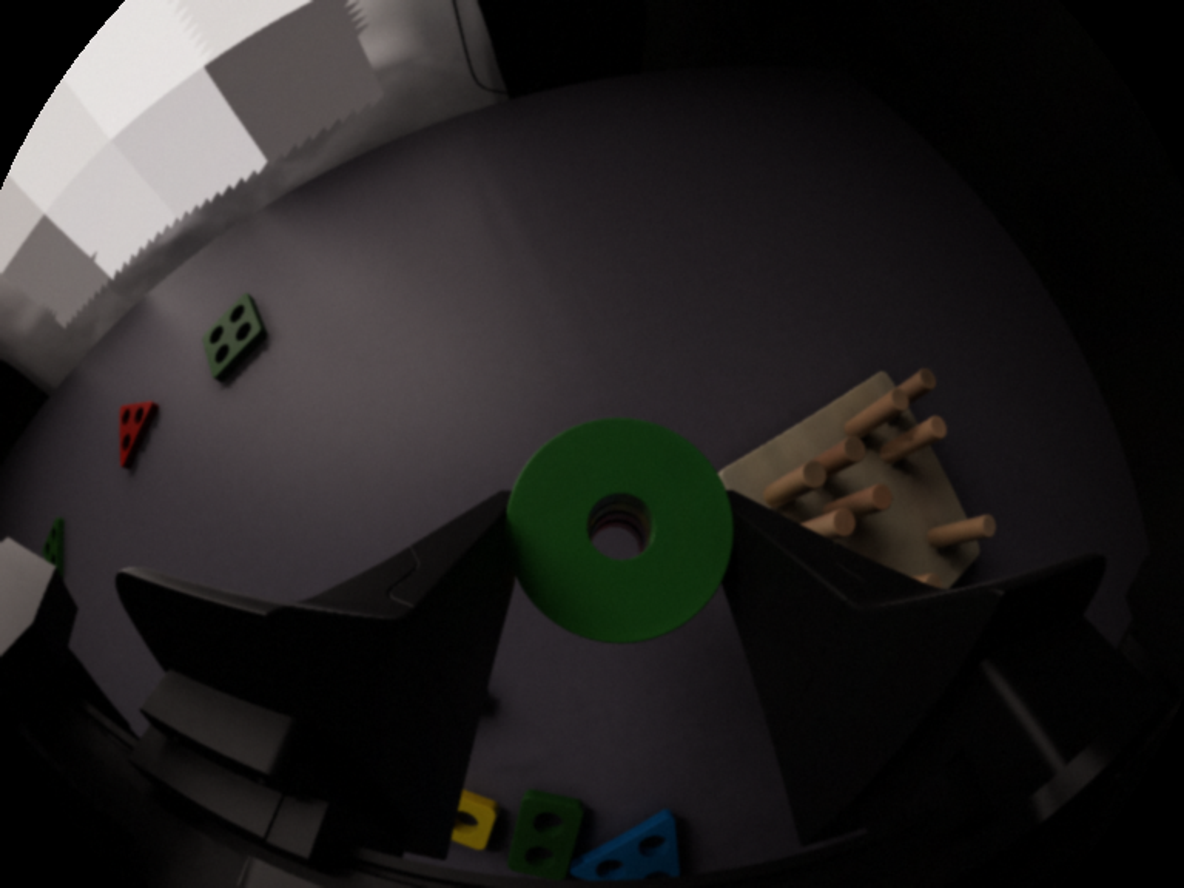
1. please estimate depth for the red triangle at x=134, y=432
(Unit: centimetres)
Around 18.7cm.
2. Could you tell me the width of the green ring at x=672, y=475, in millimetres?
That'd be about 44mm.
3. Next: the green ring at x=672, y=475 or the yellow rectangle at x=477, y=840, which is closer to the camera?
I'd say the green ring.
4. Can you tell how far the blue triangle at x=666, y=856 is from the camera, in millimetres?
It's about 128mm away.
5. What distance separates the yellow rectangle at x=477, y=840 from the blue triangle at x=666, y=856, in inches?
Around 3.2in.
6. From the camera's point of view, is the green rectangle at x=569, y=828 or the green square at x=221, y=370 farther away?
The green square is the more distant one.
